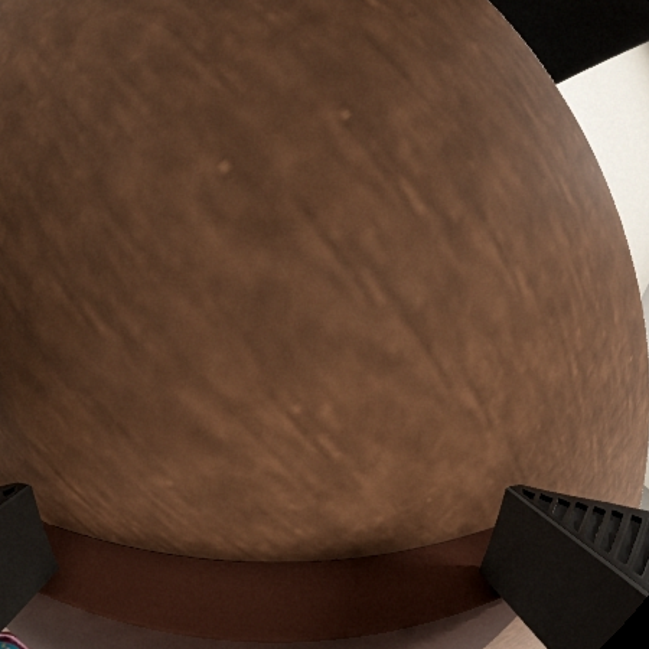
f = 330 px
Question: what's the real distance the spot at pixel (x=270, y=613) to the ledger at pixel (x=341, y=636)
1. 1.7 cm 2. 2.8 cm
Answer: 1

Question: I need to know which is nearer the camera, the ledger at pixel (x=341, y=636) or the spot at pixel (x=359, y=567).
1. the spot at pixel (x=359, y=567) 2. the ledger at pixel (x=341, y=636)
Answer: 2

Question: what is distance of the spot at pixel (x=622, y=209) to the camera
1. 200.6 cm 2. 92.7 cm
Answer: 2

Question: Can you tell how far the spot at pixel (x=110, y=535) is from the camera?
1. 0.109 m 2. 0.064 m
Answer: 2

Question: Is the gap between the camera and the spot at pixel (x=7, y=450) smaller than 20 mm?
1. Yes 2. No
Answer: 2

